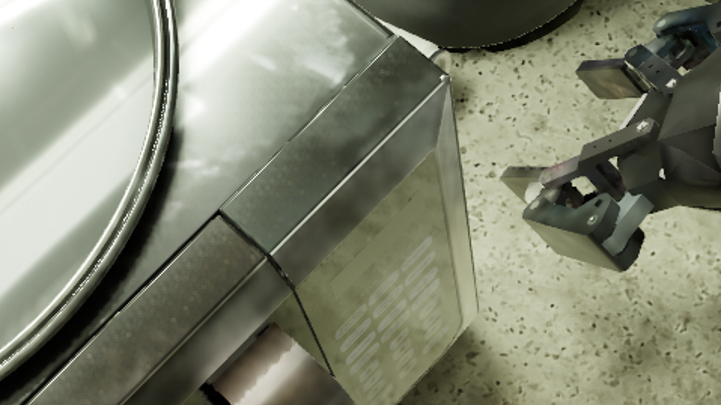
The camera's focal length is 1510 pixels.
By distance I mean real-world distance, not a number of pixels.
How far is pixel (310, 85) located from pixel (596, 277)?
30.2cm.
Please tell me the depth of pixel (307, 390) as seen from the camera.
51.6cm.
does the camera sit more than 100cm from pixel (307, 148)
No.
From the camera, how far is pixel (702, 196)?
62.7cm.
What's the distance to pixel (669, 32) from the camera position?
71.1cm.
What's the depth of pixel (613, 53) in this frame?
83.6cm.
